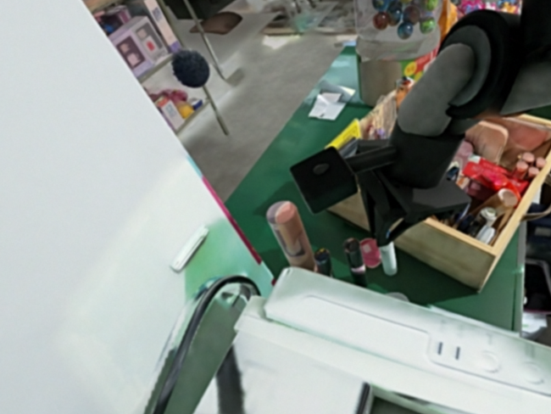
In camera coordinates, the wooden tray located at (470, 266) has a depth of 31.1 cm.
In camera coordinates, pixel (166, 135) has a depth of 22.8 cm.
In camera coordinates, pixel (36, 36) has a depth of 16.7 cm.
In camera coordinates, pixel (196, 413) has a depth of 19.7 cm.
